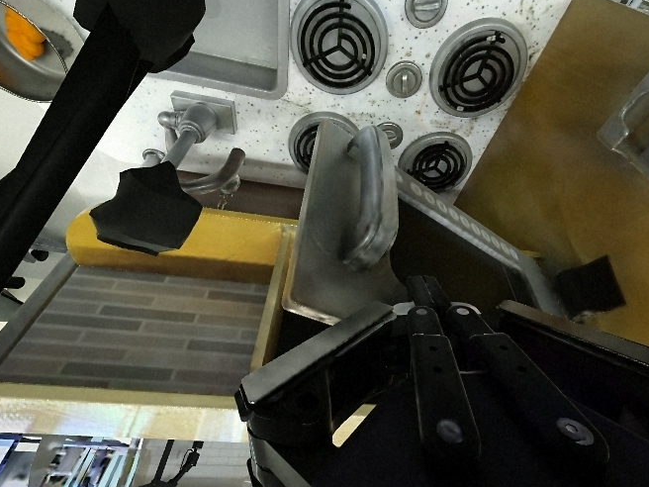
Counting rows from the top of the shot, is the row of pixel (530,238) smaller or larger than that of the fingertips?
Smaller
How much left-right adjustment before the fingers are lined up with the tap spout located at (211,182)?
Left by 0.22 m
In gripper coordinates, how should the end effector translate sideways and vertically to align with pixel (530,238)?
Right by 0.19 m, down by 0.03 m
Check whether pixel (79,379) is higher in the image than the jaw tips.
No
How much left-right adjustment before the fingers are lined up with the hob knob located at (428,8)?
Right by 0.05 m
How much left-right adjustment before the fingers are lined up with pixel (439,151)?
Right by 0.10 m
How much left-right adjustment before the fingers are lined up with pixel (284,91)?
Left by 0.16 m
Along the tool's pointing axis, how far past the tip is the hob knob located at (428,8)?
0.27 m
